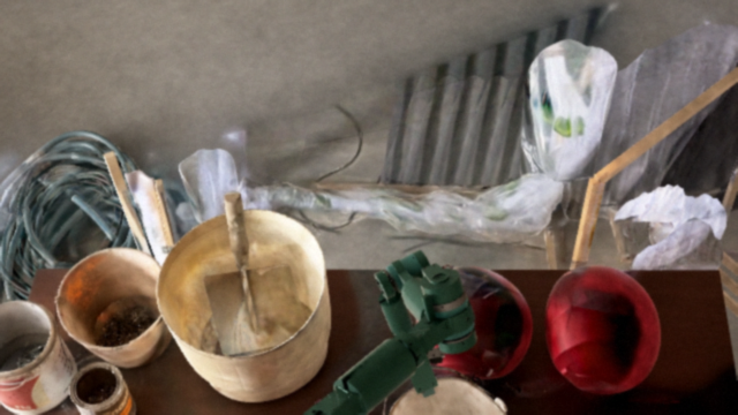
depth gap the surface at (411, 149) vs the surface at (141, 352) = 1.39 m
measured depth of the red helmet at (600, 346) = 2.20 m
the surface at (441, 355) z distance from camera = 2.15 m
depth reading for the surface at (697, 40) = 3.53 m
